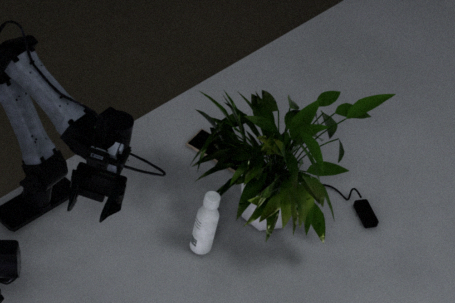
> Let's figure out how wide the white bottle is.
0.05 m
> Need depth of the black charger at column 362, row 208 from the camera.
The depth is 3.23 m.
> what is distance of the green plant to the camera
2.96 m, roughly.
